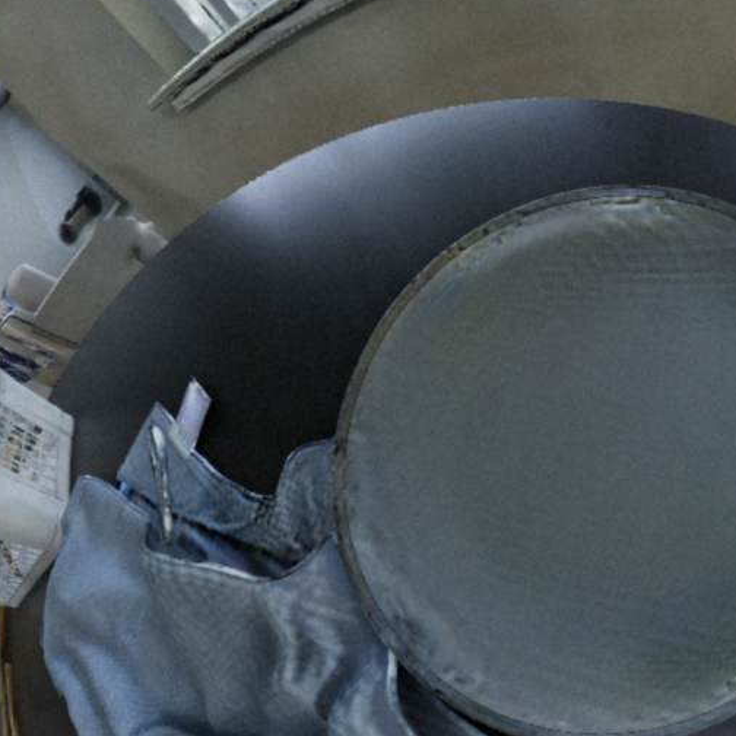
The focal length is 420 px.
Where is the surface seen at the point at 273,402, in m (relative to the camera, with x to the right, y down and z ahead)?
(-0.051, 0.019, 0.221)

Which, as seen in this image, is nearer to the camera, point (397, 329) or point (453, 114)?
point (397, 329)

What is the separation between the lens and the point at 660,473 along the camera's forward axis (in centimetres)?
10.8

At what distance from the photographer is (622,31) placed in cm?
34.7

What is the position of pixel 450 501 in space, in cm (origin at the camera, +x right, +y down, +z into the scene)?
(2.9, 4.9, 14.4)

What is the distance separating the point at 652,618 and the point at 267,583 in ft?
0.413

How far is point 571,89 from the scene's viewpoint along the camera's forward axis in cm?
45.7

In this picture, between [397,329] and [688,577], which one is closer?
[688,577]

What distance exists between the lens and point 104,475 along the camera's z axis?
297 millimetres

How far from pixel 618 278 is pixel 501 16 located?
49.1 centimetres

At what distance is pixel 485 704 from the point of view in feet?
0.303

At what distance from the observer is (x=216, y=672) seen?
13.6cm

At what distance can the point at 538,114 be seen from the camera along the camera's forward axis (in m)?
0.216

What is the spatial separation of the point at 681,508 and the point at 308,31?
26.02 inches

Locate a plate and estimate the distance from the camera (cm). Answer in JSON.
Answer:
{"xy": [716, 393], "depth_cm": 10.6}

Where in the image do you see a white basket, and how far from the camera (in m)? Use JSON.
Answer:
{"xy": [44, 491], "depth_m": 0.295}

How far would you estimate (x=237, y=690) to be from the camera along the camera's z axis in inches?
5.21

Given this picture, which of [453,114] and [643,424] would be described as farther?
[453,114]

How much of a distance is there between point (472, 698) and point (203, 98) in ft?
2.652
